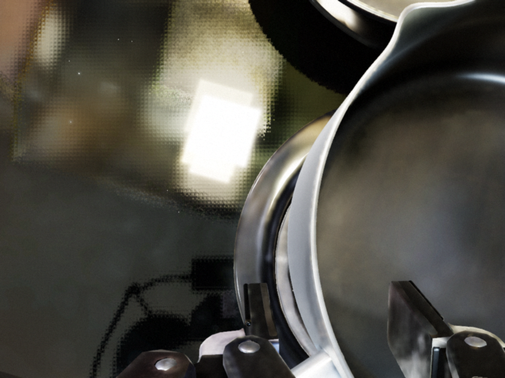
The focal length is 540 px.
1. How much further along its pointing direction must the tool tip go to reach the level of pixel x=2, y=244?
13.1 cm along the approach axis.
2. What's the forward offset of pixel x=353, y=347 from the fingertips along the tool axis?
About 9.2 cm along the axis.
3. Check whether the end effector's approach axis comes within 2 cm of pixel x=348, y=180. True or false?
false
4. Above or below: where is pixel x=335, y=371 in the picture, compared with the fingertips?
Pixel x=335, y=371 appears below the fingertips in the picture.
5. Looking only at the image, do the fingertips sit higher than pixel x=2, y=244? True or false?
False.
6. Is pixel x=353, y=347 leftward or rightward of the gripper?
Hmm, right.
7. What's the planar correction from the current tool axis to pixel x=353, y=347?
To line the gripper up with pixel x=353, y=347 in its own frame, it should move 3.3 cm to the right and 6.5 cm down.
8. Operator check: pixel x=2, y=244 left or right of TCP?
Easy: left.
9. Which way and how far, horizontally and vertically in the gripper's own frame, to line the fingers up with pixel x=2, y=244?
The gripper should go 15.4 cm to the left and 2.0 cm down.
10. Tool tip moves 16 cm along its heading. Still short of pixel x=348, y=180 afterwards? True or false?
false
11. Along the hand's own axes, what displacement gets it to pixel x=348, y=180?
The fingertips will meet pixel x=348, y=180 after a gripper-frame move of 3.4 cm to the right, 1.6 cm up and 12.4 cm forward.
